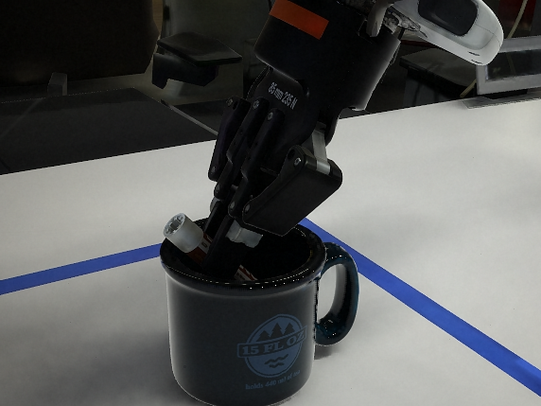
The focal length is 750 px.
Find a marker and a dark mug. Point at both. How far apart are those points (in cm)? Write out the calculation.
Marker: pixel (181, 230), depth ≈ 44.3 cm
Dark mug: pixel (274, 337), depth ≈ 44.9 cm
Difference in the image plane ≈ 8.4 cm
Depth difference = 44.9 - 44.3 = 0.6 cm
Total distance = sqrt(difference in the image plane^2 + depth difference^2) = sqrt(8.4^2 + 0.6^2) = 8.4 cm
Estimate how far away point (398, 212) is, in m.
0.763
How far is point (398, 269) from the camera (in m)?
0.651
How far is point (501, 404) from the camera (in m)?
0.486
